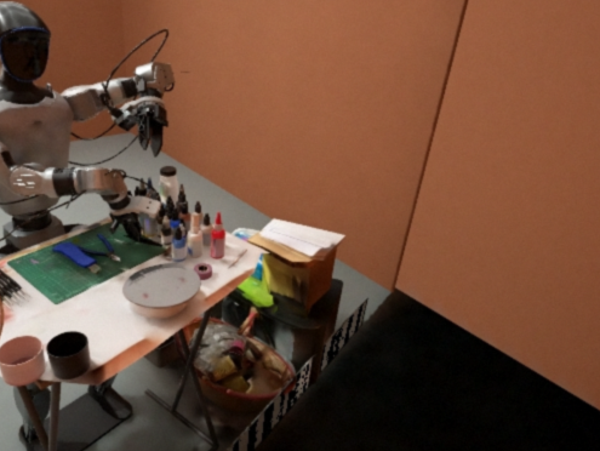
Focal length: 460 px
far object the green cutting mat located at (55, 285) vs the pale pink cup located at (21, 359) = The green cutting mat
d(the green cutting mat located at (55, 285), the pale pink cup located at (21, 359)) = 0.22 metres
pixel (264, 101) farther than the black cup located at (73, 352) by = 1.87 metres
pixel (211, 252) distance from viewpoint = 1.15 metres
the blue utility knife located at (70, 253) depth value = 1.07 metres
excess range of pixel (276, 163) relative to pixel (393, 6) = 0.80 metres
